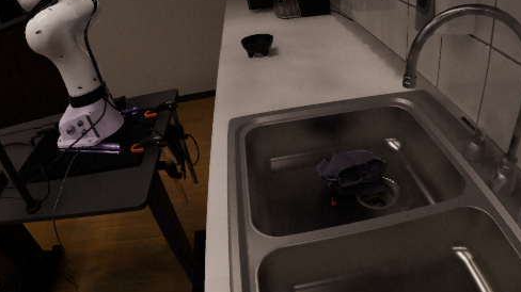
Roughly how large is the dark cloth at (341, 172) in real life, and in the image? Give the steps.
Real size ≈ 14.7 cm
Edge pixels: (318, 171), (383, 174)
Apparent size = √((383 - 318)² + (174 - 171)²) = 65 px
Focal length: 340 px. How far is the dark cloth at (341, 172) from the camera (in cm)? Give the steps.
Distance from the camera = focal length · real size / apparent size = 340 · 14.7 / 65 = 76.9 cm
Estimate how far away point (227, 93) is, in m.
1.00
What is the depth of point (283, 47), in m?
1.30
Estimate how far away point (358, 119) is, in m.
0.87
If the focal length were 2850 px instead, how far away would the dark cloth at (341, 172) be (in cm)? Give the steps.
Distance from the camera = focal length · real size / apparent size = 2850 · 14.7 / 65 = 644.5 cm
